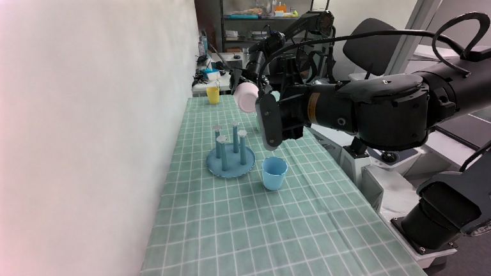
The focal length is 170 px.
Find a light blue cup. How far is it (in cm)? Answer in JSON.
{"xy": [277, 166], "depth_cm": 53.9}
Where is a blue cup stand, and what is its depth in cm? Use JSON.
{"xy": [244, 160], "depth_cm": 59.9}
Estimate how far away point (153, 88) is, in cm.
53.5
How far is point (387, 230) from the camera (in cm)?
42.4
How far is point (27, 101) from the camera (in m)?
0.18
